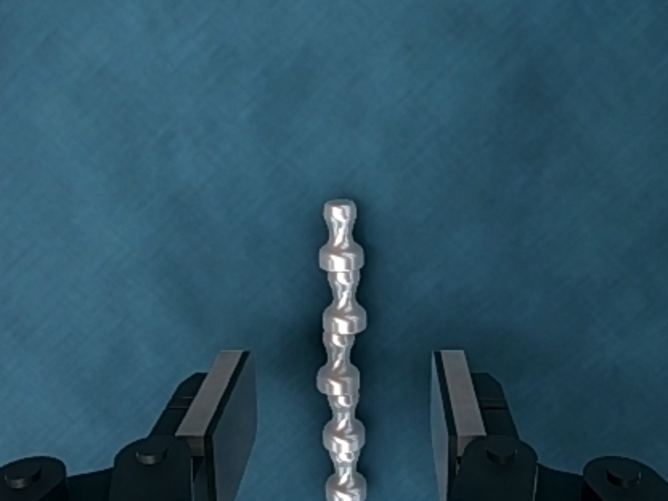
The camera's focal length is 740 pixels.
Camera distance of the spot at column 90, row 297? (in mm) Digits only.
189

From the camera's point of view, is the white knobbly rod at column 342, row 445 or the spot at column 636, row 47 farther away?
white knobbly rod at column 342, row 445

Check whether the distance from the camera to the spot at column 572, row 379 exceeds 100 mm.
yes

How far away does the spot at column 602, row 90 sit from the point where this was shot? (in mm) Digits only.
165

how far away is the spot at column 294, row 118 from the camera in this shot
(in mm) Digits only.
172

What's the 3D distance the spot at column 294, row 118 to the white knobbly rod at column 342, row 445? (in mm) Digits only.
81

